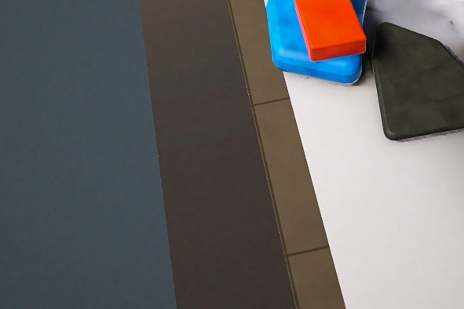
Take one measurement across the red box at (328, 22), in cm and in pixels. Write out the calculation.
Real size ≈ 6.9 cm
Edge pixels: (302, 31), (357, 14)
Size in pixels = √((357 − 302)² + (31 − 14)²) = 58 px
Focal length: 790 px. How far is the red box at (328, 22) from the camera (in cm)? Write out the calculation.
Depth = focal length × real size ÷ size in pixels = 790 × 6.9 ÷ 58 = 94.0 cm
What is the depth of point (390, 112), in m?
0.917
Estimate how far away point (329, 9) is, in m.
0.955
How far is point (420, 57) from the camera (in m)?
0.964
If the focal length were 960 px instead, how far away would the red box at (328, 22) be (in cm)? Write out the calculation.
Depth = focal length × real size ÷ size in pixels = 960 × 6.9 ÷ 58 = 114.2 cm
